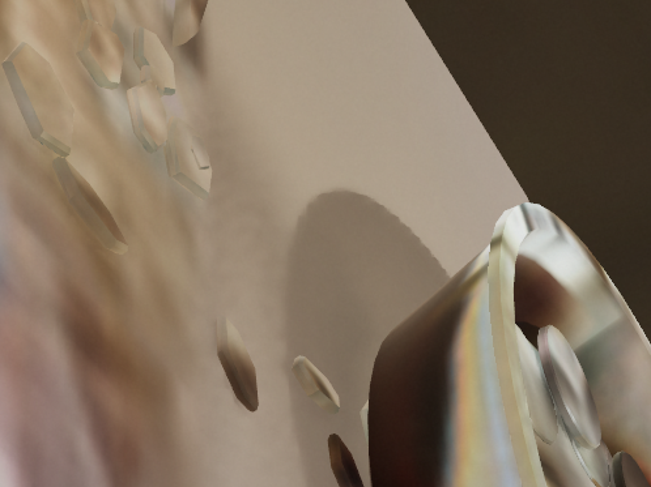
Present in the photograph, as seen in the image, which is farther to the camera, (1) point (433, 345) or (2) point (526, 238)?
(2) point (526, 238)

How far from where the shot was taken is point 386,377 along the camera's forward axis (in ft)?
0.990

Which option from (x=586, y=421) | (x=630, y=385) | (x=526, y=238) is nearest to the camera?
(x=526, y=238)

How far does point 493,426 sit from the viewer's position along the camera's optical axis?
0.894 ft

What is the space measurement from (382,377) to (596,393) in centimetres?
8.9

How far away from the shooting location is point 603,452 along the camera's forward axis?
367mm

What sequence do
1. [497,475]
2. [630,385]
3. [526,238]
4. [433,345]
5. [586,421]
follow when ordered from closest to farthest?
[497,475] → [433,345] → [526,238] → [586,421] → [630,385]

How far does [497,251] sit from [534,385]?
49mm

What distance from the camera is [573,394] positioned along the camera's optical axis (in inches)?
13.81

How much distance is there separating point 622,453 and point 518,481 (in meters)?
0.110

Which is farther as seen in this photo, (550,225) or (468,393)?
(550,225)

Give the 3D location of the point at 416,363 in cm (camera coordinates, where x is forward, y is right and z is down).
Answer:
(29.6, 1.5, 1.9)

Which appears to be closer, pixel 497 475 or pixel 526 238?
pixel 497 475

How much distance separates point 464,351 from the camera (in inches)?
11.28

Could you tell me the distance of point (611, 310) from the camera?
1.211 feet

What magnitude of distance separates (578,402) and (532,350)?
0.015m

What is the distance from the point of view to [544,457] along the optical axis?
32.6cm

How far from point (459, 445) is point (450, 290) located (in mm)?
40

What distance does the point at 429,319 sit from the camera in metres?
0.305

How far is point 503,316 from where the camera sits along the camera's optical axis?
0.921ft

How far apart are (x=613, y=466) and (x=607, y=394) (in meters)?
0.019

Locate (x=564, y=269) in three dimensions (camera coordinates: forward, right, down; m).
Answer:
(0.354, 0.045, 0.005)

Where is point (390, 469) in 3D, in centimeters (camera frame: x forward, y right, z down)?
(28.6, 1.0, 3.5)
